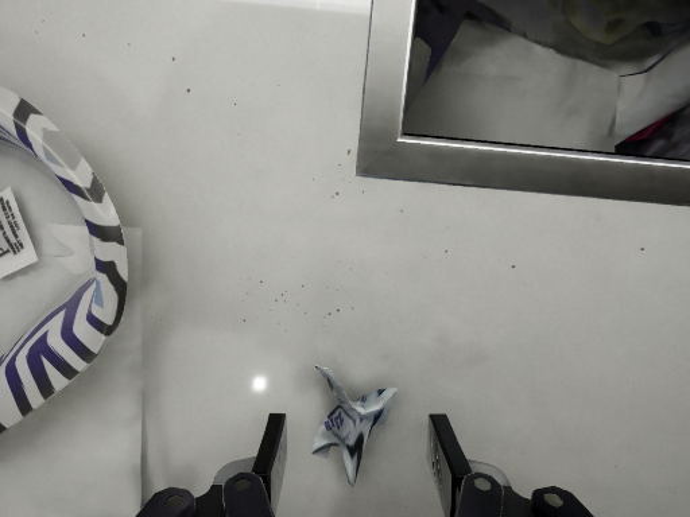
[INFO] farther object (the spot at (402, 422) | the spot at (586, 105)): spot at (586, 105)
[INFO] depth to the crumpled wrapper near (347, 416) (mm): 189
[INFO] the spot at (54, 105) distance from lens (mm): 171
